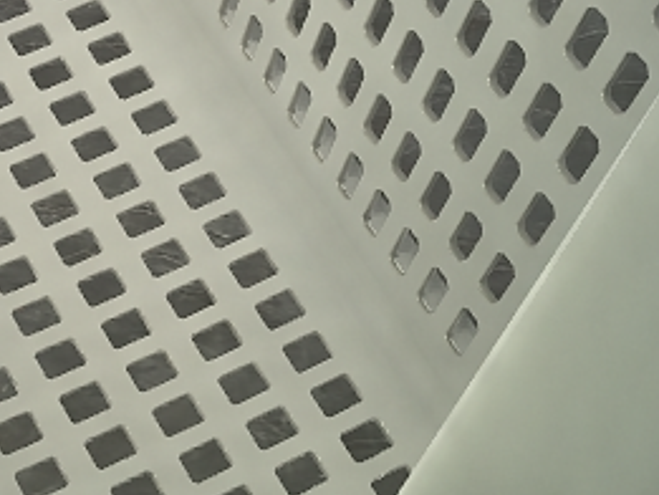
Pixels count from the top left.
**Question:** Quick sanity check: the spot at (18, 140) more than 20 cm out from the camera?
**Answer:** yes

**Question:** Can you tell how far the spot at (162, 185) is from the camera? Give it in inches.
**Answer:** 12.1

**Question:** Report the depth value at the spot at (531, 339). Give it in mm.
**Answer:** 105

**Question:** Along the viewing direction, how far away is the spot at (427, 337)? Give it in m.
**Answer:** 0.285

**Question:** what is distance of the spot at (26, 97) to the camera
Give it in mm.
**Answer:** 318

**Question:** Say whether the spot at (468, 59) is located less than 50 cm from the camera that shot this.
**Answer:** yes

